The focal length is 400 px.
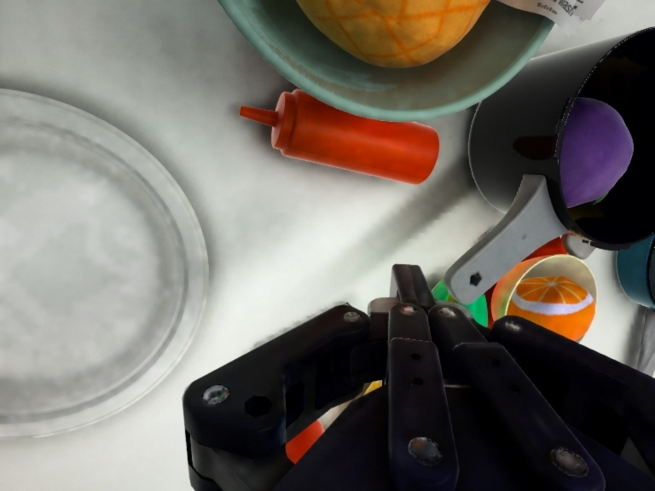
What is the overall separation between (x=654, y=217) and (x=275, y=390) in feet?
0.86

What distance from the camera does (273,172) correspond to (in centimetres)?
24.0

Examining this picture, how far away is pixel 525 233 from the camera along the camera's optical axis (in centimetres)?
21.2

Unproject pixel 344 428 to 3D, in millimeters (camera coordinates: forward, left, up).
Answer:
(83, -4, -38)

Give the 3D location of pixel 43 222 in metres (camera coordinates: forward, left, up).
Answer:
(0.207, 0.147, 0.012)

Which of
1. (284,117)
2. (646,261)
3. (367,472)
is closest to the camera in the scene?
(367,472)

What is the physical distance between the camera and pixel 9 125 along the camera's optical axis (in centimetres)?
18.4

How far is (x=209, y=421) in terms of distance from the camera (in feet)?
0.27

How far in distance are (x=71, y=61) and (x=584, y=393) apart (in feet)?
0.82

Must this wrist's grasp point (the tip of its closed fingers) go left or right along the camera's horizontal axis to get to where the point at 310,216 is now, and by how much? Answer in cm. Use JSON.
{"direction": "left", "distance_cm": 4.3}

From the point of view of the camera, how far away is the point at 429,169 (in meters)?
0.23

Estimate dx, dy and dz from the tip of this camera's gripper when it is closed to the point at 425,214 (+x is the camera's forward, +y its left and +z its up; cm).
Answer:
(10.6, -3.6, 3.8)

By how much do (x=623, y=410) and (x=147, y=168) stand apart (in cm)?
20.8

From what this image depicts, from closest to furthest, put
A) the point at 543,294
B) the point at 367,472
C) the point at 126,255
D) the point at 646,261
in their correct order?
the point at 367,472 → the point at 126,255 → the point at 543,294 → the point at 646,261

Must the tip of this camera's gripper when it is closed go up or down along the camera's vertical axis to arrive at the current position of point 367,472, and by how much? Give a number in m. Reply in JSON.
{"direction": "down", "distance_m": 0.025}

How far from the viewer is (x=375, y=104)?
169 mm

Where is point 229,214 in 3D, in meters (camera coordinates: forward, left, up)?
(0.238, 0.058, 0.019)

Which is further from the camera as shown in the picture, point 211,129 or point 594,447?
point 211,129

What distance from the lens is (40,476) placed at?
24.0 centimetres

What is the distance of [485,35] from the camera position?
0.630ft

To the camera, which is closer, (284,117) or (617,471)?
(617,471)

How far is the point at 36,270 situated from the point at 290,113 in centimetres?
15.7

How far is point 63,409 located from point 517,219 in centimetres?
26.5

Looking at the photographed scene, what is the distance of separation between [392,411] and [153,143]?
0.20 metres

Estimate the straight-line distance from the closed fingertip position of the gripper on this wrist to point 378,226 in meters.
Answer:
0.10

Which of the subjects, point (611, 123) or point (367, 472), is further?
point (611, 123)

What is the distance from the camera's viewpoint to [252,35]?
138 millimetres
